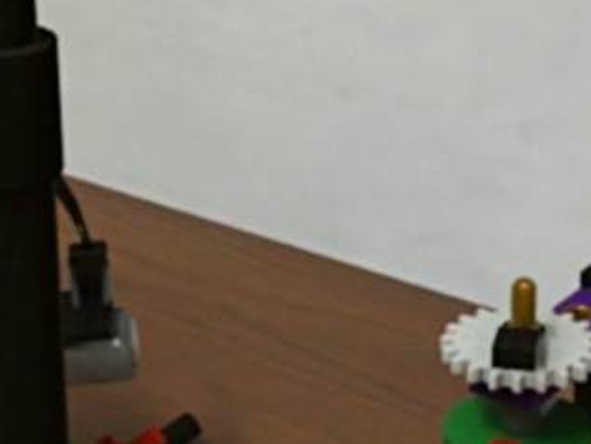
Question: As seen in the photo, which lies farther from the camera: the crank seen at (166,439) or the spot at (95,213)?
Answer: the spot at (95,213)

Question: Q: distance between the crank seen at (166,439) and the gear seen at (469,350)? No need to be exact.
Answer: approximately 0.4 m

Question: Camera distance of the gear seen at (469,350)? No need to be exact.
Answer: approximately 1.1 m

